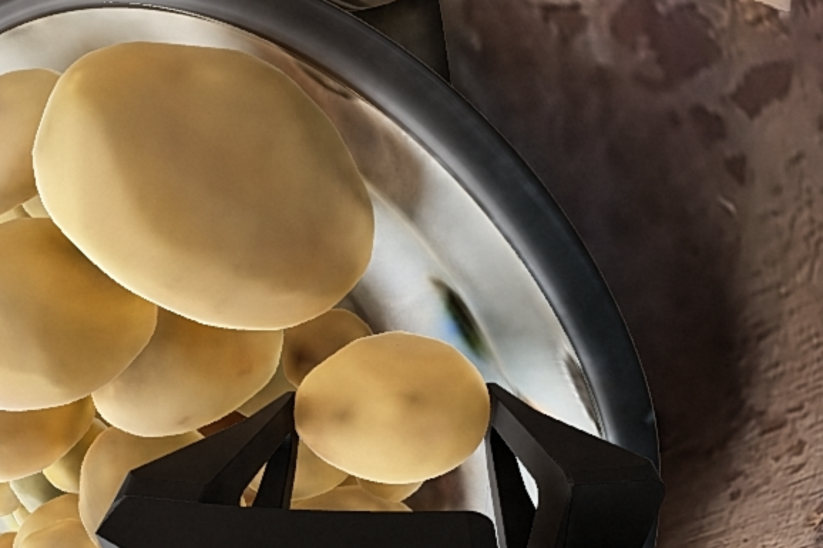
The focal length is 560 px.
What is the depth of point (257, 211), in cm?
12.7
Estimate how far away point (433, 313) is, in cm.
21.3
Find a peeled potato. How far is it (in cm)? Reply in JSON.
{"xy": [434, 402], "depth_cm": 14.0}
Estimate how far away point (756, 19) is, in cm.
14.3
